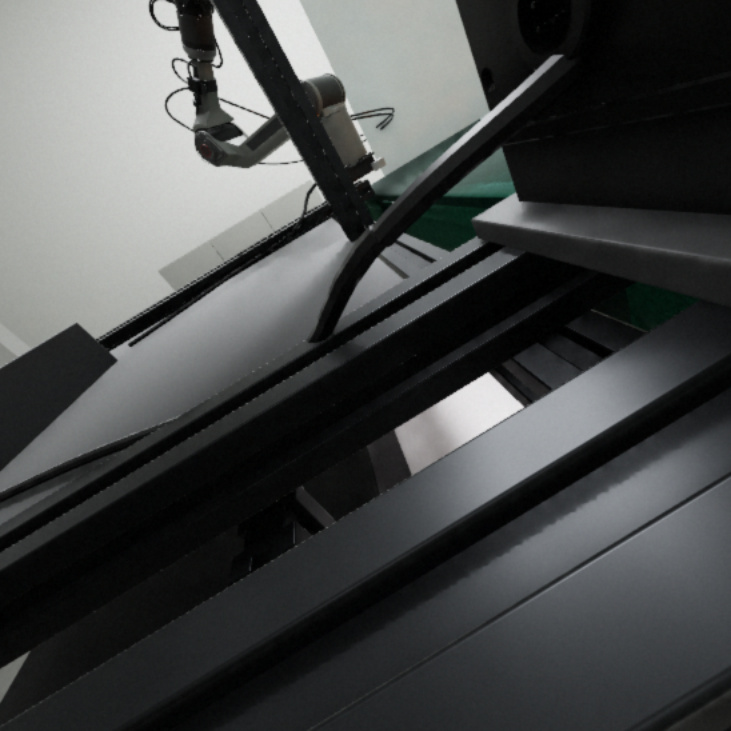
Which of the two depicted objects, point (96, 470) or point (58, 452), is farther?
point (58, 452)

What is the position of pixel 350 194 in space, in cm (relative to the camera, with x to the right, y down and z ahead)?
(-1.3, -17.2, 28.4)

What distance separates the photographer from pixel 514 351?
10.0 cm

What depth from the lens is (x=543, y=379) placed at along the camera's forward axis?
0.091 meters

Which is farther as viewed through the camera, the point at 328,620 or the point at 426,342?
the point at 426,342

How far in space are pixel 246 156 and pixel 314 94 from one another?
0.242 metres

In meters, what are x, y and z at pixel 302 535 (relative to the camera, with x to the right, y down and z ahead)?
(-0.024, 0.062, 0.145)

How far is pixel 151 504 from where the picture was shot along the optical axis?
0.338 ft

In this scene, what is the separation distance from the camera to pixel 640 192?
0.181 ft

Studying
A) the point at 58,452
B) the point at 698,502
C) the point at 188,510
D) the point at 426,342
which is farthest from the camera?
the point at 58,452

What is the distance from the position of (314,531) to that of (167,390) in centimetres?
15.1

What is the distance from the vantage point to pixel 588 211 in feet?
0.218

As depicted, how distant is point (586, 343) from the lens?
0.094 meters

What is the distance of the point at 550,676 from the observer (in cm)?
3.3

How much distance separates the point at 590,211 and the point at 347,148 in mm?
571

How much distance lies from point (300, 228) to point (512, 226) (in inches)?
21.55

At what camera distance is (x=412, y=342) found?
0.300 feet

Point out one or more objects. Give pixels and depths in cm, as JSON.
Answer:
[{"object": "wires", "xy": [346, 286], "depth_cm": 8.2}]
